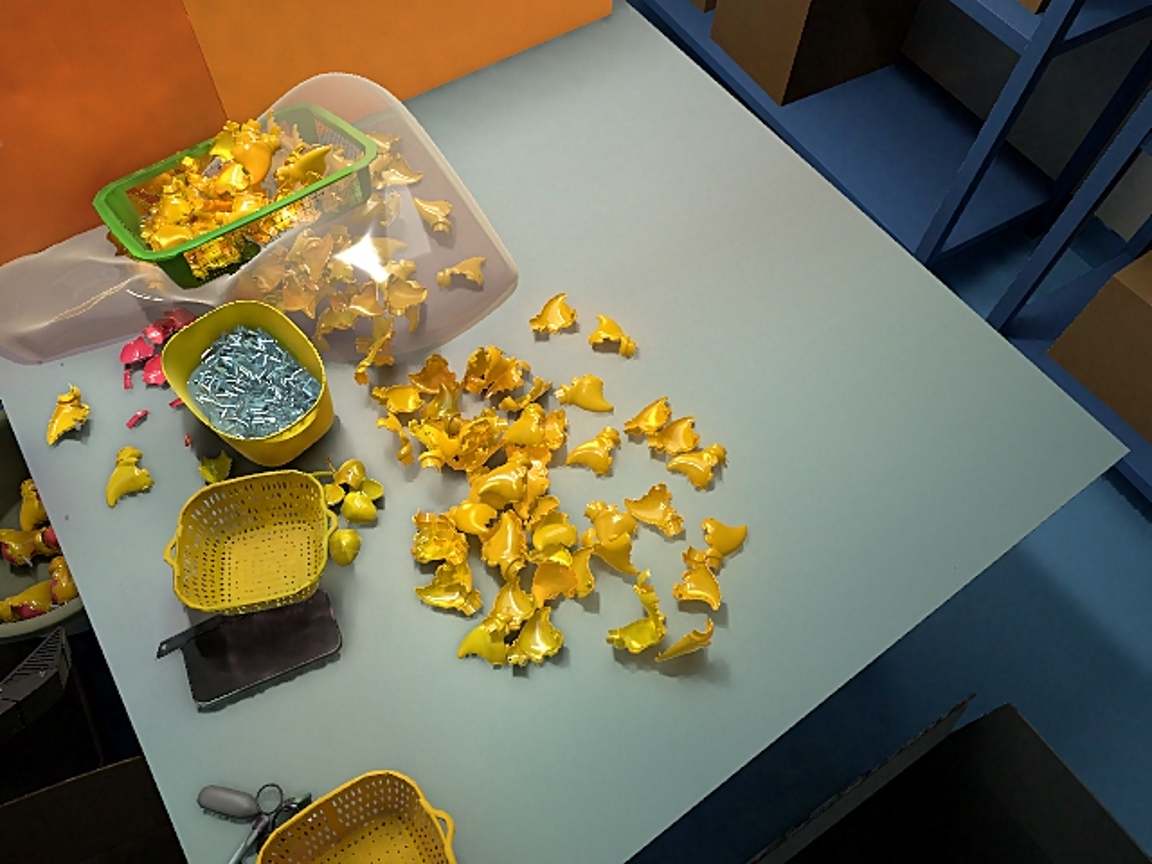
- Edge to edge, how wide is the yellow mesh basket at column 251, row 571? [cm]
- roughly 19 cm
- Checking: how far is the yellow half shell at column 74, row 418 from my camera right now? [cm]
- roughly 108 cm
